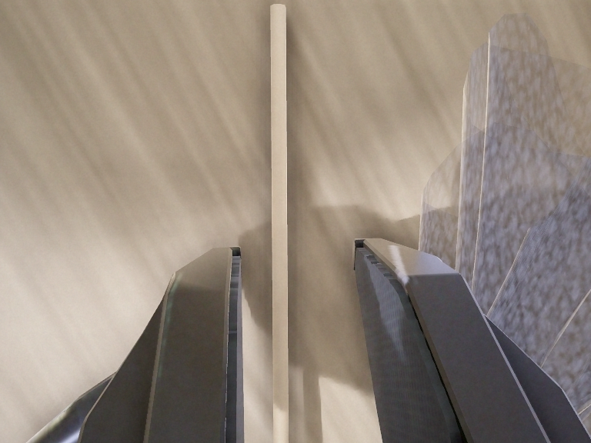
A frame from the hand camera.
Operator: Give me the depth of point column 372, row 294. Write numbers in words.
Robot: Nine centimetres
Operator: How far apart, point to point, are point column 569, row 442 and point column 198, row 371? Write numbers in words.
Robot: Four centimetres
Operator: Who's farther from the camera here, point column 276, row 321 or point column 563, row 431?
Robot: Point column 276, row 321
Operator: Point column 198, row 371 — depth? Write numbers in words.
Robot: Six centimetres
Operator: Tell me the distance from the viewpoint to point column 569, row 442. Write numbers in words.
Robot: Six centimetres
